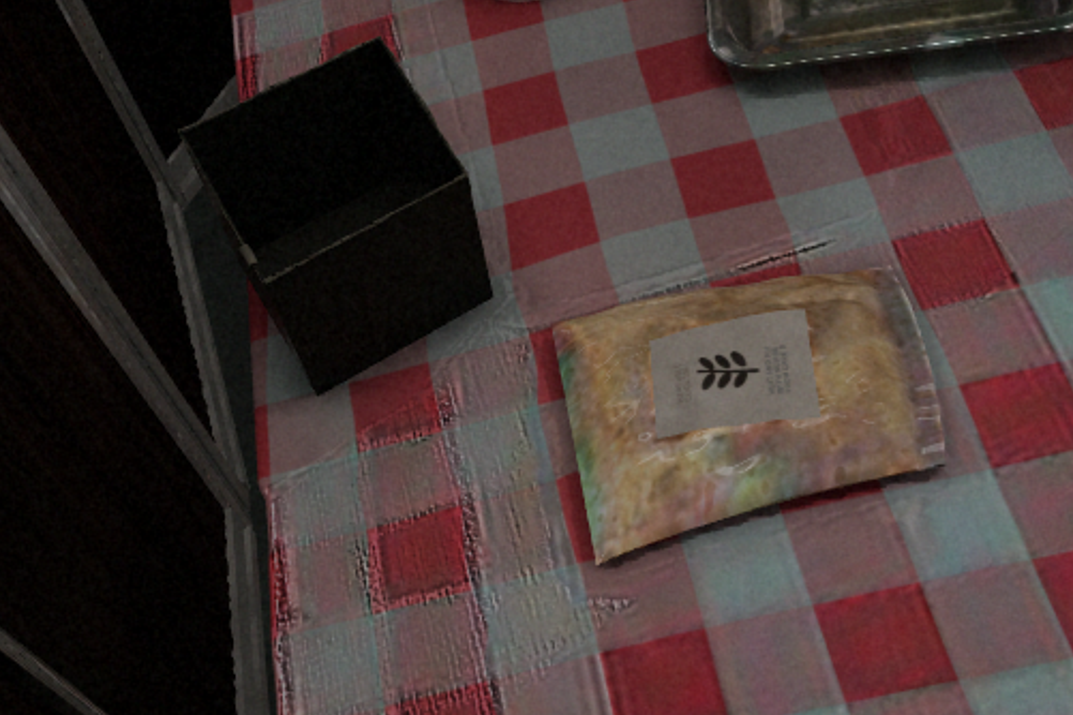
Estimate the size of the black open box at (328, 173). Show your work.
Actual size ≈ 13.5 cm
Edge pixels: (277, 83), (421, 337)
Size in pixels = √((421 - 277)² + (337 - 83)²) = 292 px
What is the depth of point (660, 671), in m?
0.472
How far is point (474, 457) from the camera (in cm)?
54.0
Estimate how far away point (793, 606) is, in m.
0.473
